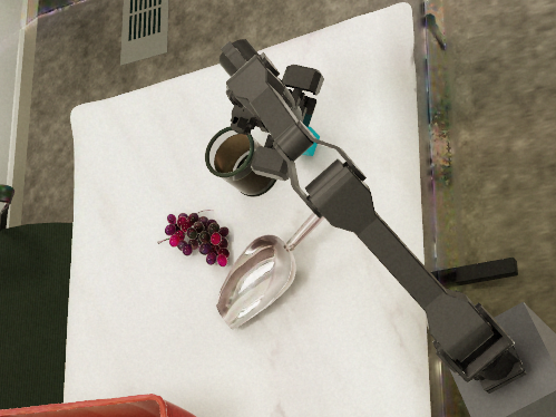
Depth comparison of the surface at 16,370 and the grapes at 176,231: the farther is the surface at 16,370.
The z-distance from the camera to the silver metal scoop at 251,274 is 2.07 m.
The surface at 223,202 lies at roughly 2.16 m from the camera.
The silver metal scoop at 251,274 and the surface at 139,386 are 0.26 m apart.
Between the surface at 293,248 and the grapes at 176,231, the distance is 0.25 m.
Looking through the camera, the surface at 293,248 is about 1.99 m away.
